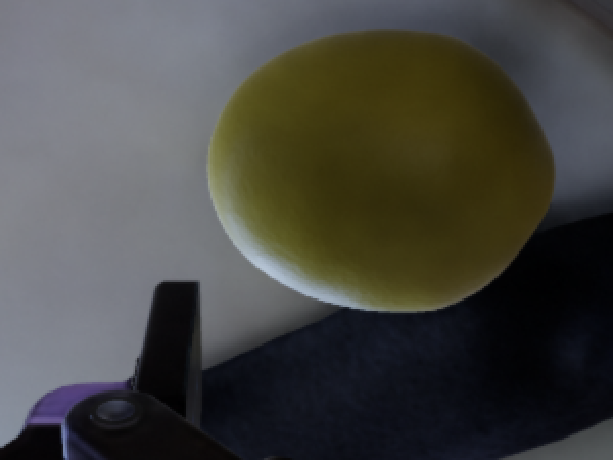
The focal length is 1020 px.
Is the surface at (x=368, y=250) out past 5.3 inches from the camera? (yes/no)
yes
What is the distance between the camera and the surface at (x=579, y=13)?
I'd estimate 0.253 metres.
